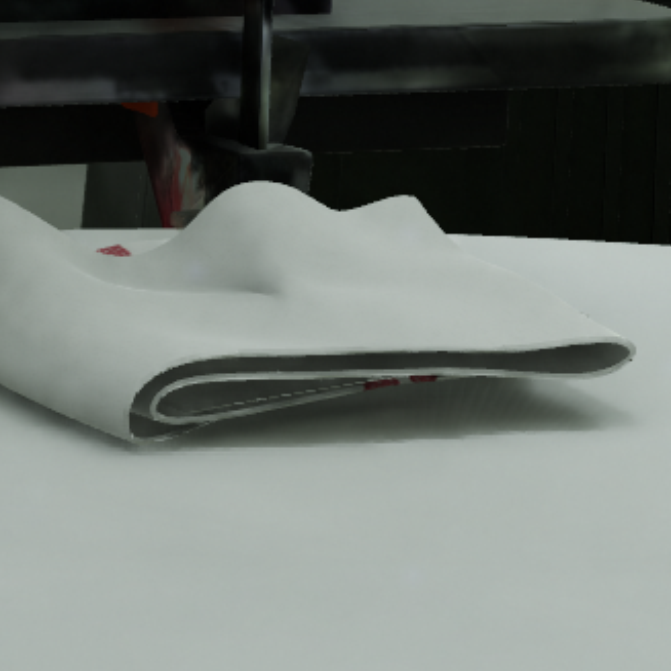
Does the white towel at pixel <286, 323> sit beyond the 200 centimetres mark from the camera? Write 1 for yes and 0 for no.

0

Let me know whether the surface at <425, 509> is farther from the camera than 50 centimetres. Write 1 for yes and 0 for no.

1

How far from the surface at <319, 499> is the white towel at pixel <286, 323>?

11.0 centimetres

